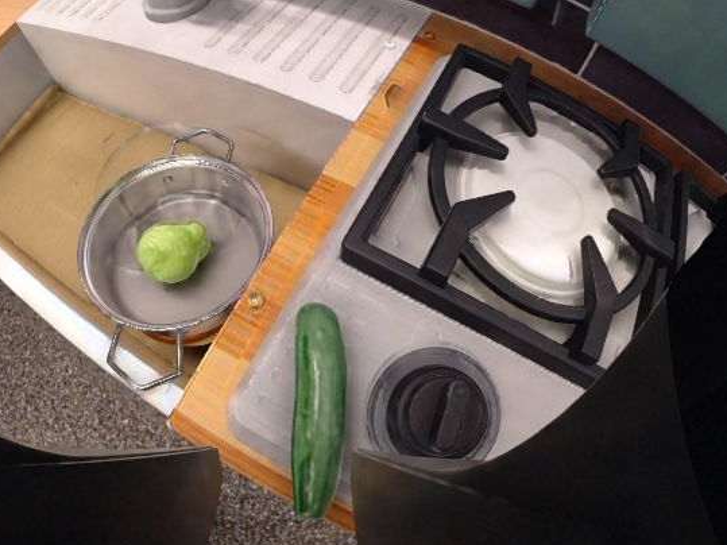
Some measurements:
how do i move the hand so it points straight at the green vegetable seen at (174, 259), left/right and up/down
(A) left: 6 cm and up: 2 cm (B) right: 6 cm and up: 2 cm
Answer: (A)
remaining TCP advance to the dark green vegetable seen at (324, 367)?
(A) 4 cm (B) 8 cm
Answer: (A)
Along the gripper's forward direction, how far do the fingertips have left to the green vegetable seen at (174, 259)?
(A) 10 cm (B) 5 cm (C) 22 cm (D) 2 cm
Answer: (A)
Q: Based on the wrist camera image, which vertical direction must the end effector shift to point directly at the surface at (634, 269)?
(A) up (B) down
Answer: (A)
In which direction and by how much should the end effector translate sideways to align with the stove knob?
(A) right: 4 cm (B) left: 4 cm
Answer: (A)
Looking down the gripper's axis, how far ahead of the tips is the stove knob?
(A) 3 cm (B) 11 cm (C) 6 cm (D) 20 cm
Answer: (A)
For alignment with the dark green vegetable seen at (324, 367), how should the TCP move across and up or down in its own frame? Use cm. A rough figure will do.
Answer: right: 1 cm and up: 1 cm
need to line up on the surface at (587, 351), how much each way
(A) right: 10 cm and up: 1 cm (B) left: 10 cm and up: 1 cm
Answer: (A)
